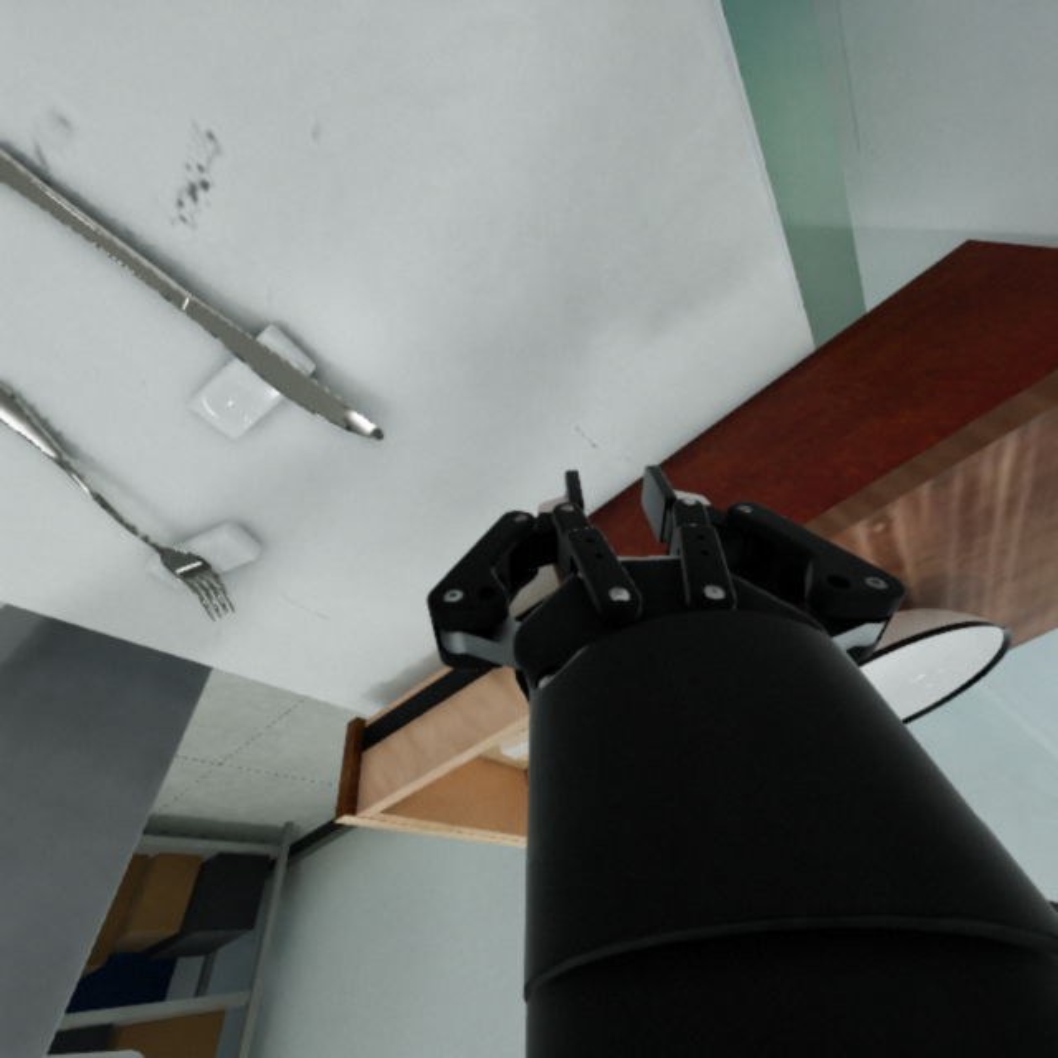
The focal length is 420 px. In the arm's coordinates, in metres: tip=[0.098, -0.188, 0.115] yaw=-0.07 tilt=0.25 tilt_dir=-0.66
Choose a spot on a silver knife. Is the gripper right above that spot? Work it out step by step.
Silver knife: pixel (156, 280)
Going straight down, the gripper lands at: (551, 393)
Offset right in the image ≈ -0.204 m
Offset up in the image ≈ 0.091 m
Image right, in the arm's axes = (cos(yaw), sin(yaw)) = (cos(-0.07), sin(-0.07)) = (0.998, -0.070)
Image up, in the arm's axes = (-sin(yaw), cos(yaw)) = (0.070, 0.998)
Move = offset right * image right + offset up * image up = -0.204 * (0.998, -0.070) + 0.091 * (0.070, 0.998) = (-0.197, 0.105) m
Target = tip + move = (0.098, -0.188) + (-0.197, 0.105) = (-0.099, -0.083) m
Length of the move = sqrt((-0.197)^2 + 0.105^2) = 0.223 m
Lined up (within 0.02 m)? 0.223 >= 0.02, so no
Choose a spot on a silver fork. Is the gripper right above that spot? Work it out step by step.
Silver fork: pixel (184, 562)
Going straight down, the gripper lands at: (551, 393)
Offset right in the image ≈ -0.284 m
Offset up in the image ≈ -0.083 m
Image right, in the arm's axes = (cos(yaw), sin(yaw)) = (cos(-0.07), sin(-0.07)) = (0.998, -0.070)
Image up, in the arm's axes = (-sin(yaw), cos(yaw)) = (0.070, 0.998)
Move = offset right * image right + offset up * image up = -0.284 * (0.998, -0.070) + (-0.083) * (0.070, 0.998) = (-0.289, -0.063) m
Target = tip + move = (0.098, -0.188) + (-0.289, -0.063) = (-0.191, -0.251) m
Length of the move = sqrt((-0.289)^2 + (-0.063)^2) = 0.296 m
Lined up (within 0.02 m)? 0.296 >= 0.02, so no
